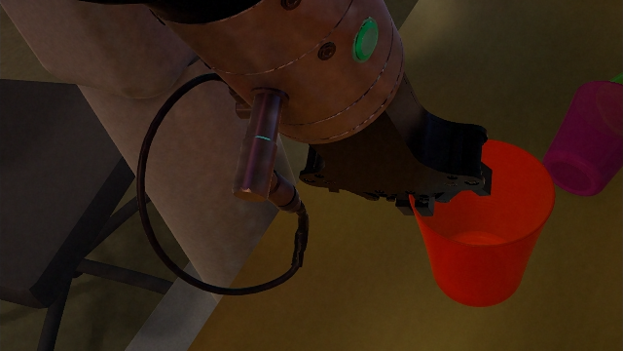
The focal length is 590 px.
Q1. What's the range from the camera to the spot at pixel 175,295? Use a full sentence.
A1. The spot at pixel 175,295 has a depth from the camera of 113.7 cm.

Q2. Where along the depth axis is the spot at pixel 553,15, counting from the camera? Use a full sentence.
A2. Measured from the camera, the spot at pixel 553,15 is 69.1 cm away.

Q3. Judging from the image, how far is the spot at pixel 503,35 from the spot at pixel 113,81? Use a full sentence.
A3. The vector from the spot at pixel 503,35 to the spot at pixel 113,81 has a length of 44.1 cm.

